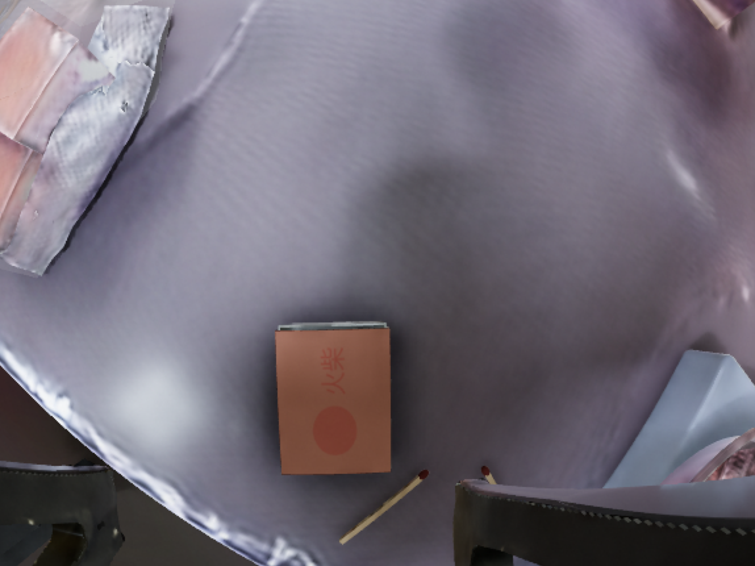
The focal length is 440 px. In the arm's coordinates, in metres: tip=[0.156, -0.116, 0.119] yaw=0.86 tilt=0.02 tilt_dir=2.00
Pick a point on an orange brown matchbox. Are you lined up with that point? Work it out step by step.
Orange brown matchbox: at (318, 420)
Where the gripper would land: (302, 423)
Offset right in the image ≈ 0.006 m
Offset up in the image ≈ 0.001 m
Image right, in the arm's axes = (cos(yaw), sin(yaw)) = (cos(0.86), sin(0.86)) = (0.652, 0.758)
Image up, in the arm's axes = (-sin(yaw), cos(yaw)) = (-0.758, 0.652)
Move = offset right × image right + offset up × image up = 0.006 × (0.652, 0.758) + 0.001 × (-0.758, 0.652) = (0.003, 0.005) m
New position = tip + move = (0.156, -0.116) + (0.003, 0.005) = (0.159, -0.111) m
Length of the move = √(0.003² + 0.005²) = 0.006 m
Lined up (within 0.02 m)? 0.006 < 0.02, so yes
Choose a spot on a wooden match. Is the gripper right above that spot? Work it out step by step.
Wooden match: at (353, 533)
Where the gripper would land: (302, 423)
Offset right in the image ≈ 0.017 m
Offset up in the image ≈ -0.047 m
Image right, in the arm's axes = (cos(yaw), sin(yaw)) = (cos(0.86), sin(0.86)) = (0.652, 0.758)
Image up, in the arm's axes = (-sin(yaw), cos(yaw)) = (-0.758, 0.652)
Move = offset right × image right + offset up × image up = 0.017 × (0.652, 0.758) + (-0.047) × (-0.758, 0.652) = (0.047, -0.018) m
New position = tip + move = (0.156, -0.116) + (0.047, -0.018) = (0.203, -0.134) m
Length of the move = √(0.047² + (-0.018)²) = 0.050 m
Lined up (within 0.02 m)? 0.050 ≥ 0.02, so no
